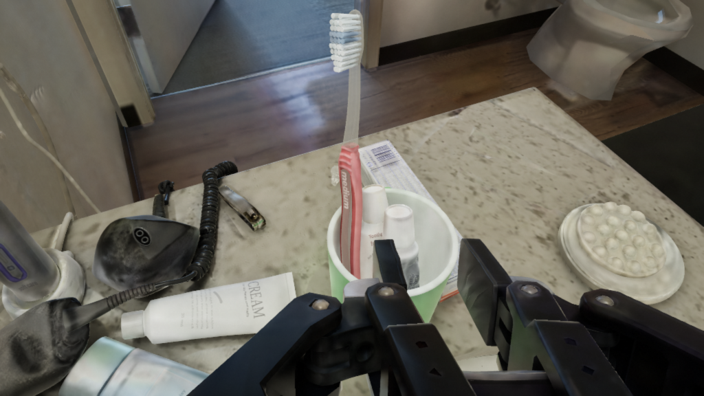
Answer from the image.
Estimate how far from the lens the toothbrush @ (349, 43) is. Answer in cm.
About 22.1 cm.
Depth estimate for the white tube @ (210, 313), please. Answer in cm.
About 29.5 cm.
Is the distance from the camera to the point at (313, 156) greater than the distance to the point at (385, 388)?
Yes.
I need to know which of the white cord @ (80, 190) and the point at (88, 195) is farther from the camera.
The point at (88, 195).
Compute the depth of the point at (466, 78) in camera coordinates. Answer in cm.
About 200.6 cm.
I'd like the distance from the camera to the point at (573, 260). Answer in cm.
About 34.9 cm.
Tell me how far it is between the white cord @ (80, 190) and the white tube @ (210, 313). Answer in cm.
About 29.2 cm.
